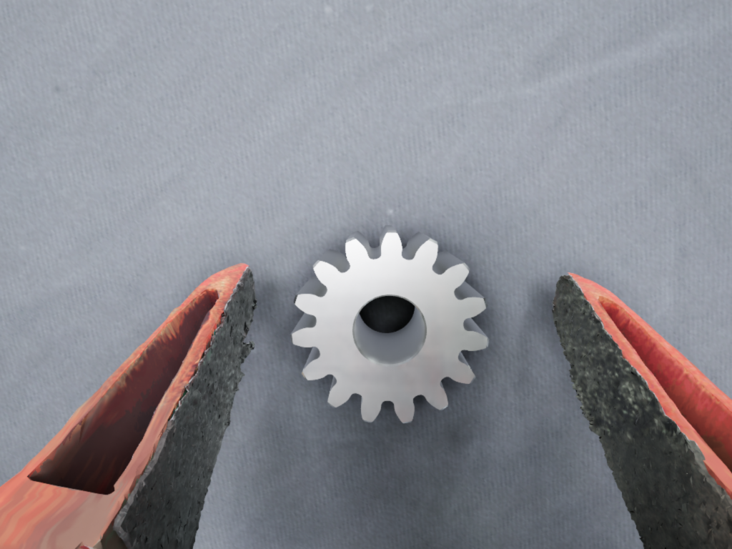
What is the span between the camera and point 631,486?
70mm

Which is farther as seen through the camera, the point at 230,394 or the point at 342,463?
the point at 342,463

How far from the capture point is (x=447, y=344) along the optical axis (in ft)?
0.320

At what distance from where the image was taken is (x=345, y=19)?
0.112 m

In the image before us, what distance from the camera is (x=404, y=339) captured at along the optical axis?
0.369ft

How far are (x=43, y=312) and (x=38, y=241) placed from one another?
0.019m

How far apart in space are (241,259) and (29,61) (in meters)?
0.071

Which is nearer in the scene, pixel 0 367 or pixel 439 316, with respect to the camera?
pixel 439 316

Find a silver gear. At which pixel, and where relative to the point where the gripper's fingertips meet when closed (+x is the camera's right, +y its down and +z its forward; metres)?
(382, 364), offset (-0.005, 0.012, -0.005)

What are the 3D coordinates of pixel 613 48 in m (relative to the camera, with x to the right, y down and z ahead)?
(0.060, -0.055, 0.112)

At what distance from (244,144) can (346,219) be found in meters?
0.032

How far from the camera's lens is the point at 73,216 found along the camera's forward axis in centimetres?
12.0

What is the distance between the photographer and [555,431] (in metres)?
0.127

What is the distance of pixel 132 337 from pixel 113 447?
0.064 meters

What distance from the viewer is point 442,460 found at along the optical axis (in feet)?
0.423

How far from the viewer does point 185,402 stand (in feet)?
0.216

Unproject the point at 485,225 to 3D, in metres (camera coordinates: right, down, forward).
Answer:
(0.031, -0.013, 0.119)
